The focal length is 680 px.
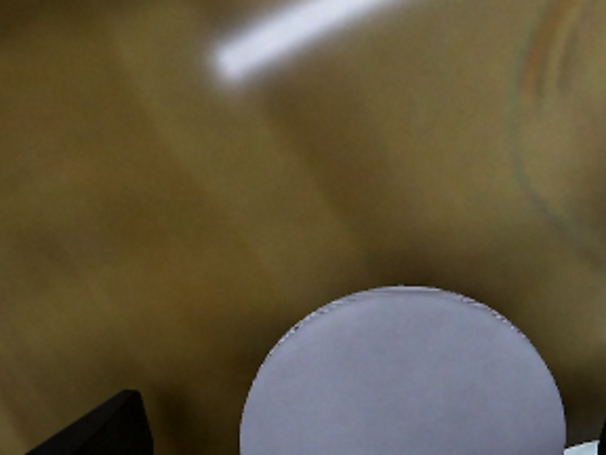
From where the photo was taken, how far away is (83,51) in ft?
0.309

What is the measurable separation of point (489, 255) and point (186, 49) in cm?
5.7

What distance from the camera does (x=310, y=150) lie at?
10.0cm

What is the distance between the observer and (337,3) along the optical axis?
91mm

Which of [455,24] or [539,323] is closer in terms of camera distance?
[455,24]

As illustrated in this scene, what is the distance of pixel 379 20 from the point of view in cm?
9.2

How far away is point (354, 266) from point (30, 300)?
5.7cm

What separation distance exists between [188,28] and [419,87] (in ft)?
0.113

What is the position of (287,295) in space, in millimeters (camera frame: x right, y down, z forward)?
(-3, 11, 110)

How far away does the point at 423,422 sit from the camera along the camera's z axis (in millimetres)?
105

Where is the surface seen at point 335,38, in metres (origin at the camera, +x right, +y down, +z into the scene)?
(0.004, -0.026, 0.093)

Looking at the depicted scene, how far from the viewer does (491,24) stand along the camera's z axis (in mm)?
91

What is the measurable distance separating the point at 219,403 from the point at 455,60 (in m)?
0.072

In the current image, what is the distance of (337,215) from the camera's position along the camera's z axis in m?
0.104

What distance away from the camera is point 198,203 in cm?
10.4

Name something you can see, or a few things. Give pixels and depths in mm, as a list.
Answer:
- white lid (468,453): 105 mm
